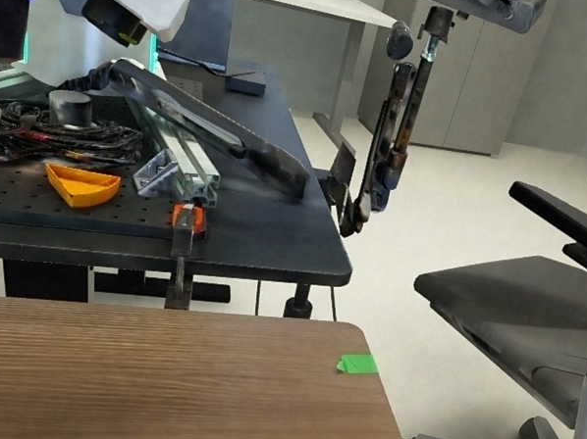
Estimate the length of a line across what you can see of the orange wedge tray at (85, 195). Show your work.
Real size: about 6.1 cm
Edges: (51, 184), (113, 196)
Size in pixels = sqrt((113 - 51)^2 + (196 - 184)^2) = 63 px
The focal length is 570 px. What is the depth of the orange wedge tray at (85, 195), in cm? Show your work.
Distance from the camera = focal length * real size / size in pixels = 570 * 6.1 / 63 = 55.2 cm
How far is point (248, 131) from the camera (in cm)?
72.3
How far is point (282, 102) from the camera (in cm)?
114.7
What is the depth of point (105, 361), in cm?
41.9
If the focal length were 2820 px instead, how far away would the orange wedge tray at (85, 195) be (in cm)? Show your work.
Distance from the camera = focal length * real size / size in pixels = 2820 * 6.1 / 63 = 273.0 cm
